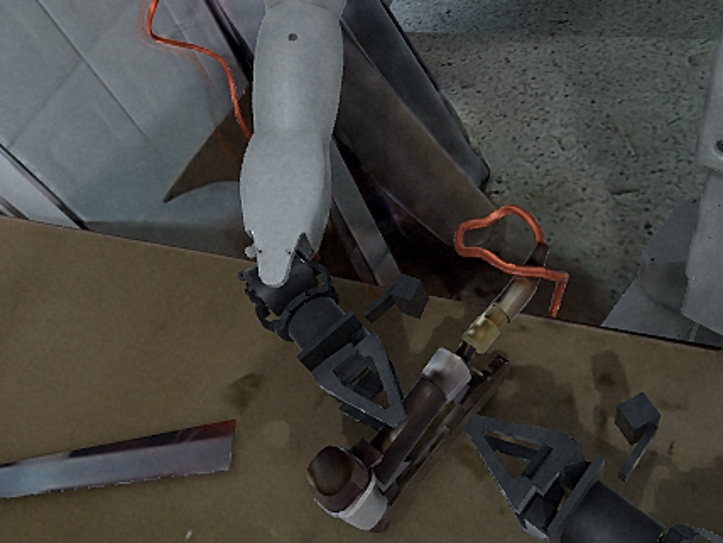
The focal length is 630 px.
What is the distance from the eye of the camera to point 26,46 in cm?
94.7

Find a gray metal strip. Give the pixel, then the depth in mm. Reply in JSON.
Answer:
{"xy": [117, 467], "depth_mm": 760}

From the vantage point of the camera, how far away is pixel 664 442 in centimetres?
60.9

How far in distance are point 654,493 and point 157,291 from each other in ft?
2.132

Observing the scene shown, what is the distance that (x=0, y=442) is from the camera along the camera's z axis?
2.740 ft

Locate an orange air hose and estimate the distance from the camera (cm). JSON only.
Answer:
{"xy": [494, 259], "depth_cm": 60.7}

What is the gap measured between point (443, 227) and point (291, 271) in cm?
123.7

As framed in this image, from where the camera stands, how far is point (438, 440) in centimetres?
63.2

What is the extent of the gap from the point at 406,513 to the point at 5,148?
0.787 m

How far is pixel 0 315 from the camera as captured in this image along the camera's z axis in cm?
95.9

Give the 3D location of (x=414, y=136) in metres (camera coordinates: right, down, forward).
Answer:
(0.140, -0.357, 1.644)

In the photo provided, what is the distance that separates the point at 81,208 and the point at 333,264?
0.717m

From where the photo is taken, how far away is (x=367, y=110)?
1.523 m

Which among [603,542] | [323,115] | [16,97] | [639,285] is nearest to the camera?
[603,542]

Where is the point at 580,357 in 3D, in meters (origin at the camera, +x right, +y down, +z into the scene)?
(0.231, 0.090, 0.673)

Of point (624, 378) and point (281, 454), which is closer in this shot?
point (624, 378)

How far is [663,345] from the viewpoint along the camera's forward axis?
2.147ft

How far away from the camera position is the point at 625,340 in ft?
2.191

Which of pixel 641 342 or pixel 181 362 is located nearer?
pixel 641 342
